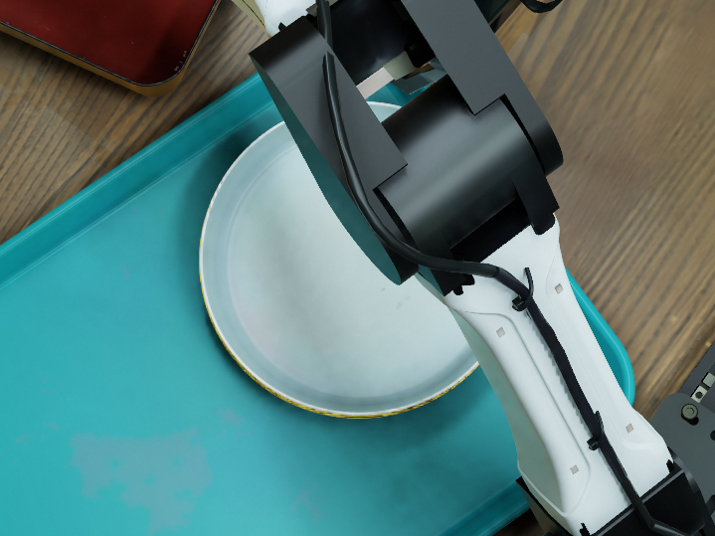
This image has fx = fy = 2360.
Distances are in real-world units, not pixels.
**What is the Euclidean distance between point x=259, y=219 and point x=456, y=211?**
roughly 38 cm

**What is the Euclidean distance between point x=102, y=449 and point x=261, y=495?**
roughly 10 cm

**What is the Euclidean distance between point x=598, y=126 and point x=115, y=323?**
roughly 31 cm

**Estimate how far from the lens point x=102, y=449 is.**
roughly 136 cm

